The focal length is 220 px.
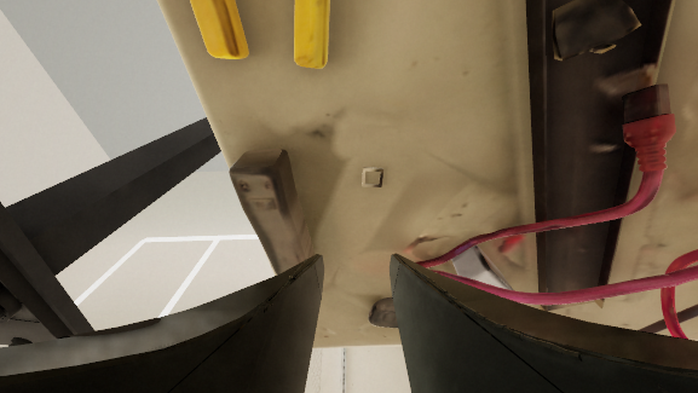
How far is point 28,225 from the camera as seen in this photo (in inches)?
8.76

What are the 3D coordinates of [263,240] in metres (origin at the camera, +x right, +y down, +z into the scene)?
(-0.054, 0.028, 0.144)

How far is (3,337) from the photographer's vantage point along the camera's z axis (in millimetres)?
240

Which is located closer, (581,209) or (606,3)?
(606,3)

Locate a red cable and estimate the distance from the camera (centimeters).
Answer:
(655, 123), 9.6 centimeters

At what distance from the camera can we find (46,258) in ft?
0.749

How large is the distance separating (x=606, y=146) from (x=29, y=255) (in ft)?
1.391

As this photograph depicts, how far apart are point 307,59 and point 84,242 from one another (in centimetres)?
33.9

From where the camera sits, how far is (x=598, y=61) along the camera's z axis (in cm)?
10.1

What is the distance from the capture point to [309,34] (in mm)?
93

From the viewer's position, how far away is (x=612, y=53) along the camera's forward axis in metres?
0.099

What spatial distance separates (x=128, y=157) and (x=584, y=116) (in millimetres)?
498

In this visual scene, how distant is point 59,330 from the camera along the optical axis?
0.239 meters

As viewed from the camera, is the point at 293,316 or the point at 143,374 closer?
the point at 143,374

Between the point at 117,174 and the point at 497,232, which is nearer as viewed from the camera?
the point at 497,232

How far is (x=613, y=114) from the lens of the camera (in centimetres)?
11.3

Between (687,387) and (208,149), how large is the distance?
0.552m

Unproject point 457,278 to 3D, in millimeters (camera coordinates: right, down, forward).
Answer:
(66, 50, 132)

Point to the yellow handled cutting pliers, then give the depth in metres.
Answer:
(224, 17), 0.091 metres
